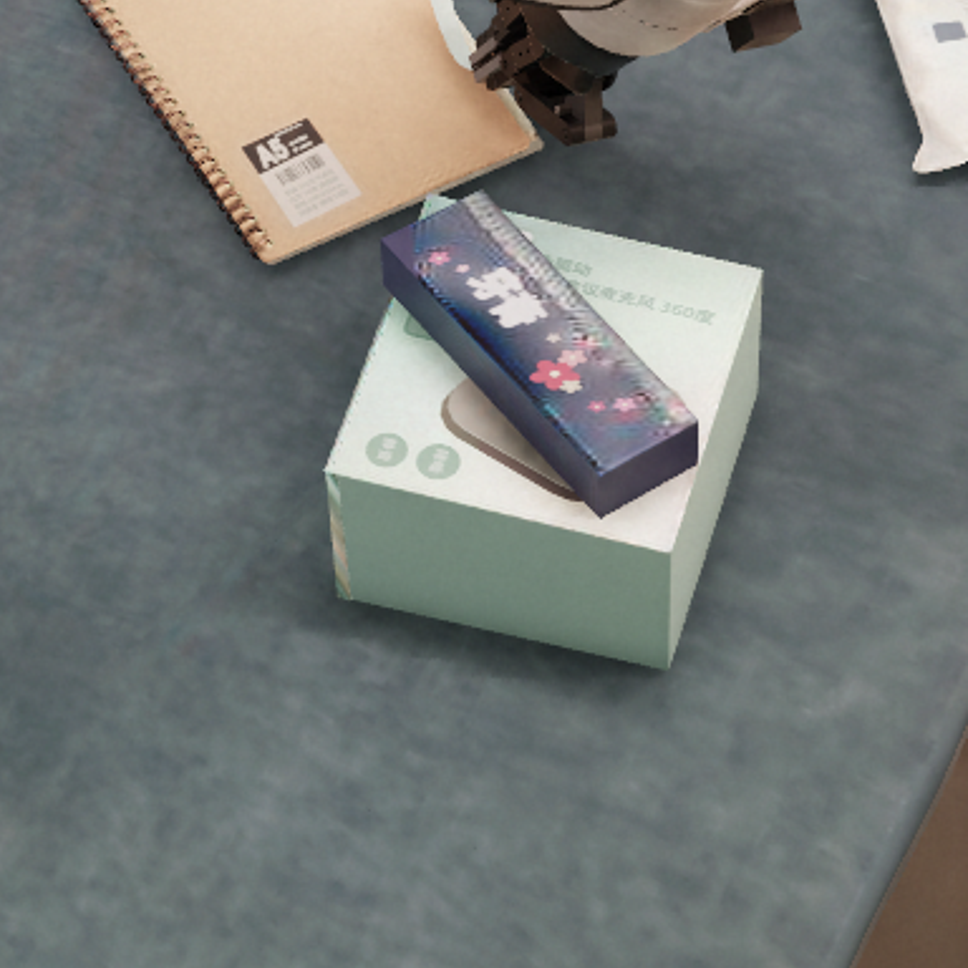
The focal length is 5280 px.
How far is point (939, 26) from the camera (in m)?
2.582
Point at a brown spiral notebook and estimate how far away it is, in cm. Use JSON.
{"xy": [316, 41], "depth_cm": 263.1}
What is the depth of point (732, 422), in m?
2.438
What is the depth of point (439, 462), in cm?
237.3
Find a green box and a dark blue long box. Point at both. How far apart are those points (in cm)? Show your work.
Green box: pixel (510, 558), depth ≈ 238.4 cm
Dark blue long box: pixel (462, 306), depth ≈ 237.7 cm
Gap across the image ≈ 11.6 cm
Depth gap = 238.4 - 237.7 = 0.7 cm
Total distance = sqrt(gap across the image^2 + depth gap^2) = sqrt(11.6^2 + 0.7^2) = 11.6 cm
